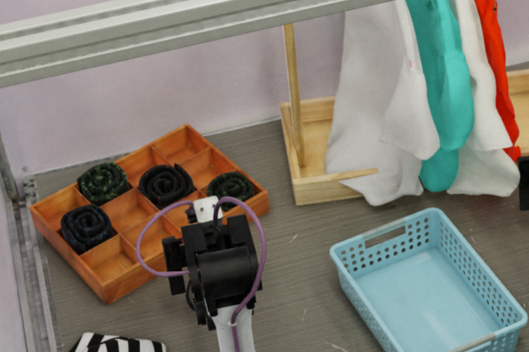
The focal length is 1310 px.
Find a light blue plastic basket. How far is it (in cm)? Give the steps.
Position in the image: (467, 327)
Opposite edges: (372, 333), (481, 258)
Size in the image = sqrt((481 - 372)^2 + (333 - 258)^2) = 132 px
Actual size ≈ 21.5 cm
Depth = focal length * actual size / size in the image = 1310 * 21.5 / 132 = 213.4 cm
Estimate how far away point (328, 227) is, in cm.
233.5
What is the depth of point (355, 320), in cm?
216.4
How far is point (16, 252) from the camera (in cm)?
241.4
